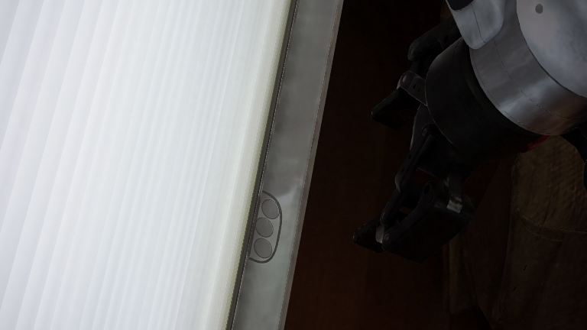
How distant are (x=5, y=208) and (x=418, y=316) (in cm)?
151.6

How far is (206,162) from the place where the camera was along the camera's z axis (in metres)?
0.93

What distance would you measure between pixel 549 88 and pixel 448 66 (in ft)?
0.27

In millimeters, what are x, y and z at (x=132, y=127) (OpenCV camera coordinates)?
(-69, -16, 748)

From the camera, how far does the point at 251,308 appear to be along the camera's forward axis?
116.5 centimetres

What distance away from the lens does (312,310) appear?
2049 millimetres

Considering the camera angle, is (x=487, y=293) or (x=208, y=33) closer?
(x=208, y=33)

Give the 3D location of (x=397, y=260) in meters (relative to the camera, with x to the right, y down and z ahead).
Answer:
(0.124, 0.114, 2.083)

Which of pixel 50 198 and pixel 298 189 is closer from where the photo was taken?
pixel 50 198

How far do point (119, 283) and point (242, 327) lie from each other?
1.337 feet

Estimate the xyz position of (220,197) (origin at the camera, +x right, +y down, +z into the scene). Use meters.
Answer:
(-0.041, 0.018, 0.972)

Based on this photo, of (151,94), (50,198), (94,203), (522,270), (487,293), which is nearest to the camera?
(50,198)

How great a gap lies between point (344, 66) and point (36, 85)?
1.68 meters

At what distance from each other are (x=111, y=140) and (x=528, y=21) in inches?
11.87

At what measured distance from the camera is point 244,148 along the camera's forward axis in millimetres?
1076

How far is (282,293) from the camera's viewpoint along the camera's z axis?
1.17m

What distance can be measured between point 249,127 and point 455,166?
5.65 inches

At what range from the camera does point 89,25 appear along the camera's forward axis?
0.64 meters

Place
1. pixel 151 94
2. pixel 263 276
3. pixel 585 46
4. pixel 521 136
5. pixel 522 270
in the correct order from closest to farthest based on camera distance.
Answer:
pixel 151 94 < pixel 585 46 < pixel 521 136 < pixel 263 276 < pixel 522 270

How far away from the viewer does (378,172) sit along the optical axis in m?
2.15

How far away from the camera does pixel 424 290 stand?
205.8 cm

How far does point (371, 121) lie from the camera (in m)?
2.19

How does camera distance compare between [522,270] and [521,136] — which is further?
[522,270]
